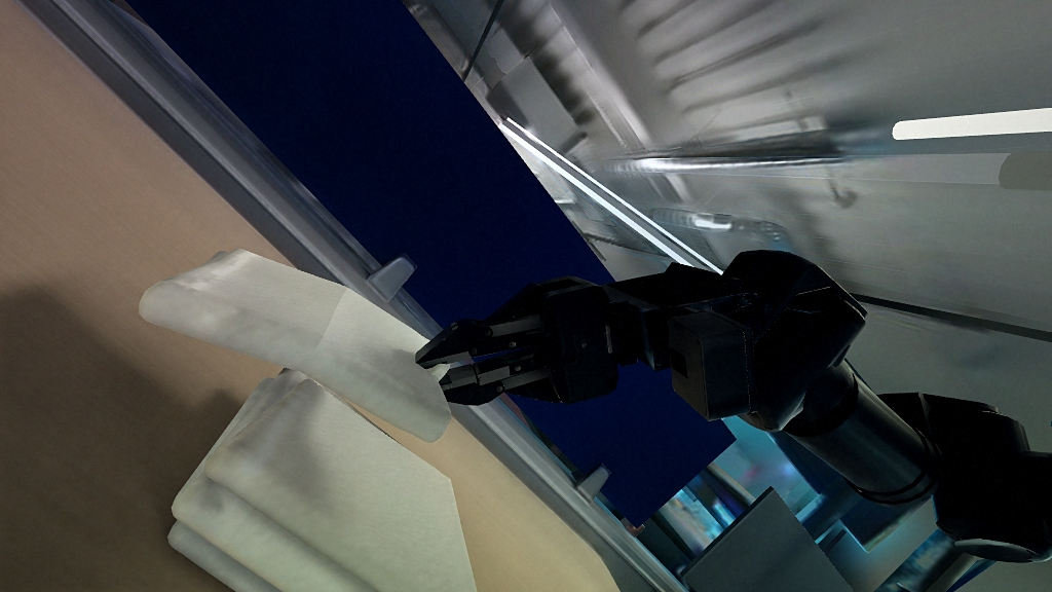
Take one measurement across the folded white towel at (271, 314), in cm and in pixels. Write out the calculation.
Physical size: about 14.8 cm
Opposite edges: (178, 274), (440, 387)
Size in pixels = sqrt((440 - 178)^2 + (387 - 274)^2) = 285 px
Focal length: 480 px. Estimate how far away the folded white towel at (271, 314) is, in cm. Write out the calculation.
Depth = focal length * physical size / size in pixels = 480 * 14.8 / 285 = 24.9 cm
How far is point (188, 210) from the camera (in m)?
0.556
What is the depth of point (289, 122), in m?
0.721
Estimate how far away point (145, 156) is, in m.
0.568
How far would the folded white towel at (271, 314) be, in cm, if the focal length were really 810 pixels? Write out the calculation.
Depth = focal length * physical size / size in pixels = 810 * 14.8 / 285 = 42.1 cm
